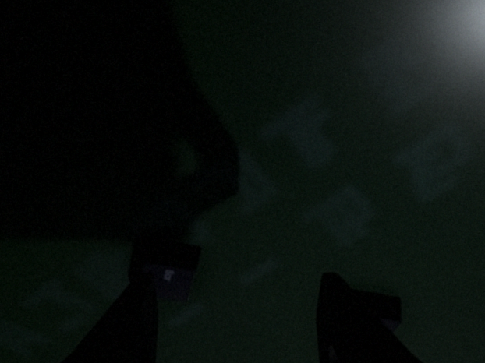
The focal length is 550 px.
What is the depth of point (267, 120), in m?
0.134
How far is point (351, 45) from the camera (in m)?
0.123
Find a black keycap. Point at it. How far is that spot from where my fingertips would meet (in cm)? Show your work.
Where the fingertips would meet: pixel (237, 293), depth ≈ 11.7 cm
Black keycap: pixel (182, 259), depth ≈ 15.3 cm
Forward = object depth - fingertip depth = 15.3 - 11.7 = 3.6 cm
Right of the fingertips ≈ -1.5 cm
Down from the fingertips ≈ -0.5 cm
Straight-line distance = sqrt(forward^2 + right^2 + down^2) = sqrt(3.6^2 + (-1.5)^2 + (-0.5)^2) = 3.9 cm
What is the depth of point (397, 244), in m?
0.156
